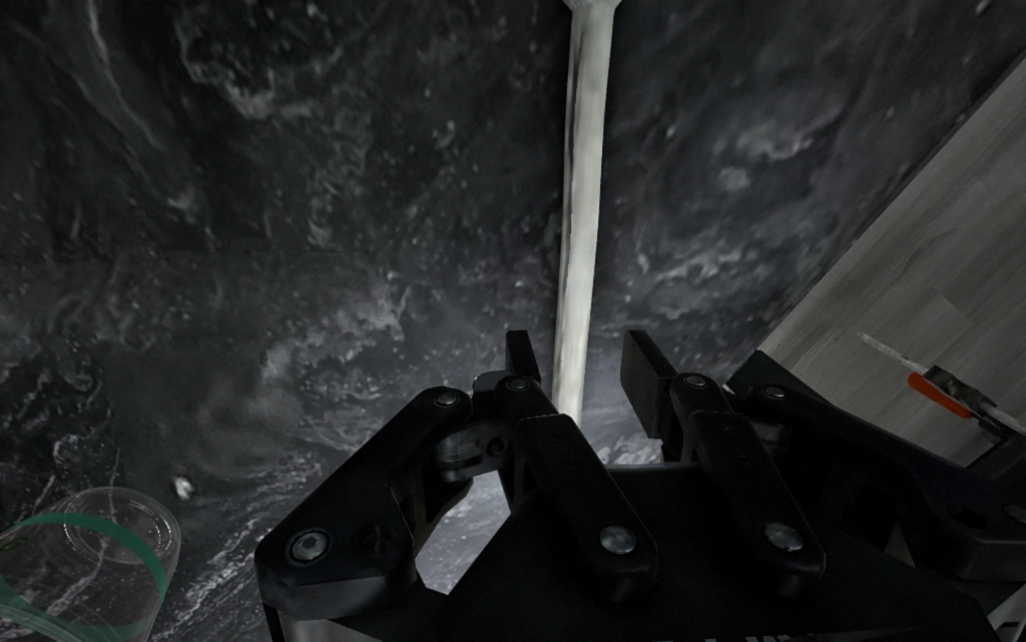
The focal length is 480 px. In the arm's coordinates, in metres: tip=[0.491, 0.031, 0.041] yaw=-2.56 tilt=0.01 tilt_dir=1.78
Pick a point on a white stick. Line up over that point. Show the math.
White stick: pixel (582, 89)
Spot straight below the gripper: (566, 334)
Error right in the picture: about -0.001 m
Error up in the picture: about 0.087 m
Picture right, in the arm's axes = (cos(yaw), sin(yaw)) = (cos(-2.56), sin(-2.56)) = (-0.836, -0.549)
Picture up, in the arm's axes = (-sin(yaw), cos(yaw)) = (0.549, -0.836)
Move = error right * picture right + error up * picture up = -0.001 * (-0.836, -0.549) + 0.087 * (0.549, -0.836) = (0.049, -0.072) m
Target = tip + move = (0.491, 0.031) + (0.049, -0.072) = (0.540, -0.041) m
Distance to move = sqrt(0.049^2 + (-0.072)^2) = 0.087 m
Lined up already (within 0.02 m)? 0.087 >= 0.02, so no
